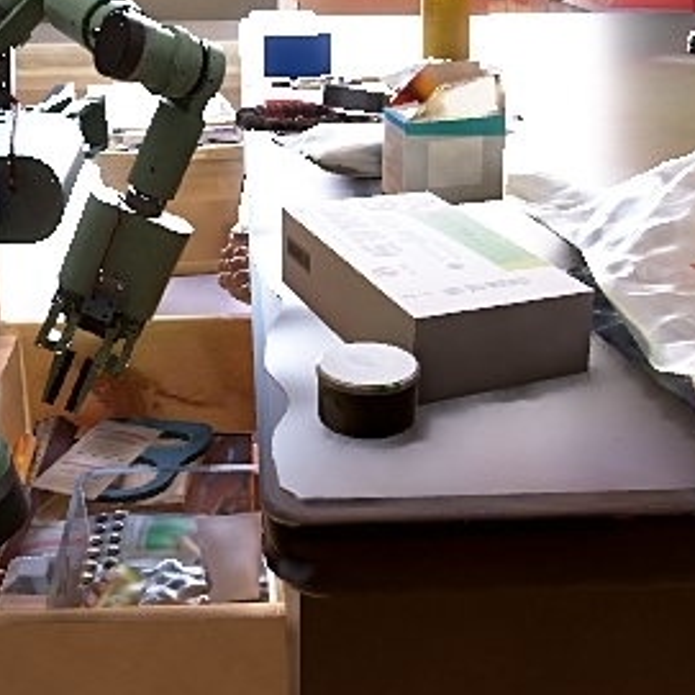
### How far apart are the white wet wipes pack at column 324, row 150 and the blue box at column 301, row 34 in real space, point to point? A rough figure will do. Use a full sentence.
In the real scene, the white wet wipes pack at column 324, row 150 and the blue box at column 301, row 34 are separated by 43 centimetres, point to point.

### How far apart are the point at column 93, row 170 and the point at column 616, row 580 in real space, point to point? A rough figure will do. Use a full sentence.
In the real scene, the point at column 93, row 170 and the point at column 616, row 580 are separated by 244 centimetres, point to point.

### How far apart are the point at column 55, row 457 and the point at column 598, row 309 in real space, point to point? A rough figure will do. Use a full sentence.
In the real scene, the point at column 55, row 457 and the point at column 598, row 309 are separated by 59 centimetres, point to point.

